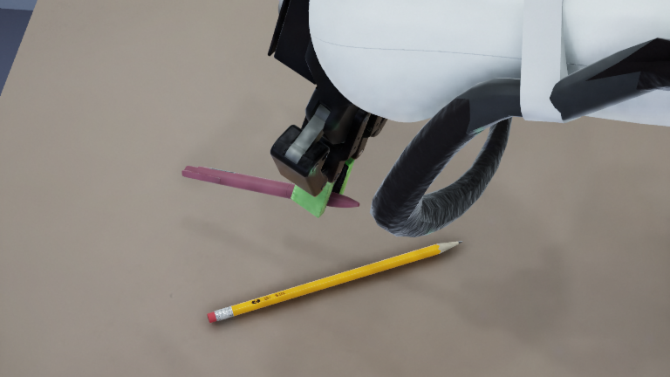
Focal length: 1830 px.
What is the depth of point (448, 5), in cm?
81.3
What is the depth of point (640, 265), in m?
1.257
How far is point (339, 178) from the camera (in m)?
1.154
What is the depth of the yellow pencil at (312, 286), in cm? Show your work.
Physical size: about 18.4 cm
Edge pixels: (208, 318), (462, 241)
Size in the image = sqrt((462 - 208)^2 + (318 - 241)^2) = 265 px
Depth = focal length * physical size / size in the image = 1830 * 18.4 / 265 = 127.1 cm
